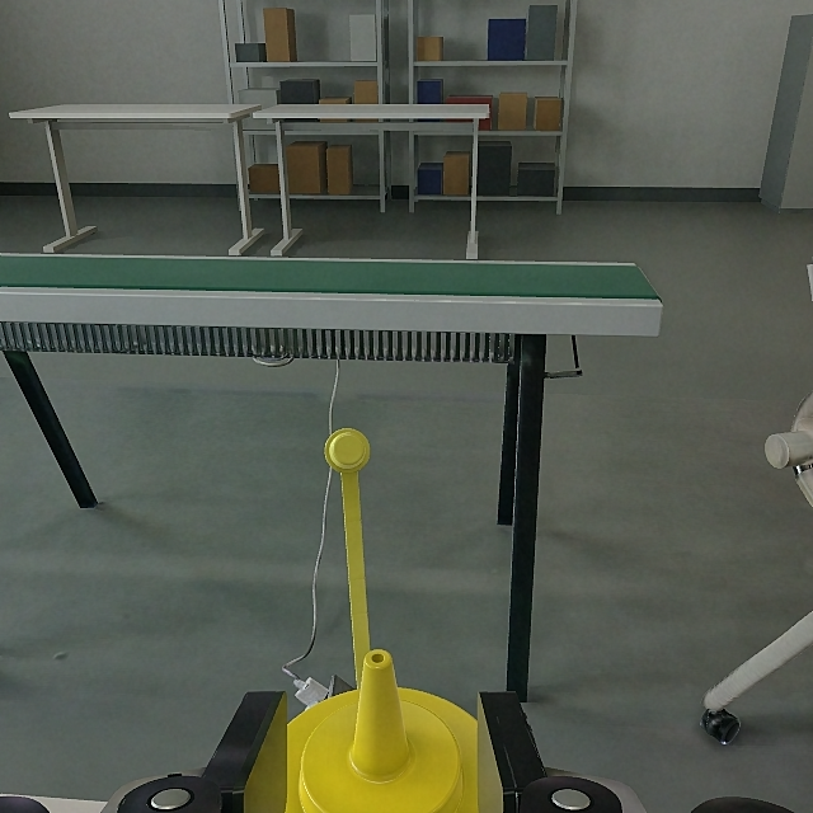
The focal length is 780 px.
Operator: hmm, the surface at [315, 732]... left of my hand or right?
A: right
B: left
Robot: B: left
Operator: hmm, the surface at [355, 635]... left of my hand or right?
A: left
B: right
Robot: A: left
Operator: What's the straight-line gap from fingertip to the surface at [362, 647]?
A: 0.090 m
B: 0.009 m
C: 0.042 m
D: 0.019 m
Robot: A: 0.090 m
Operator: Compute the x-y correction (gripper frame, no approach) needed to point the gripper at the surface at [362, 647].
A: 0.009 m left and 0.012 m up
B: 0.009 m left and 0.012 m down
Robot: B: 0.009 m left and 0.012 m down
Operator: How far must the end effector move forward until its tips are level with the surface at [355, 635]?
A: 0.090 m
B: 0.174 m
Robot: A: 0.090 m
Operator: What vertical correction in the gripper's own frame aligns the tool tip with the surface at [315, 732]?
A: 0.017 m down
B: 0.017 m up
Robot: A: 0.017 m down
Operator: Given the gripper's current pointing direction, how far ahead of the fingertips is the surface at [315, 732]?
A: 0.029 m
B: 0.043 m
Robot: B: 0.043 m
